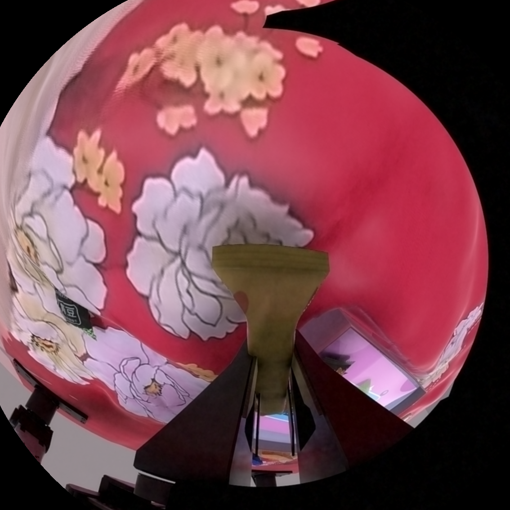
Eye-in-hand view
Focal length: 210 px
[INFO] the black green pea packet L/R of the jaws: Left.
[INFO] the black green pea packet camera range: 11.0 cm.
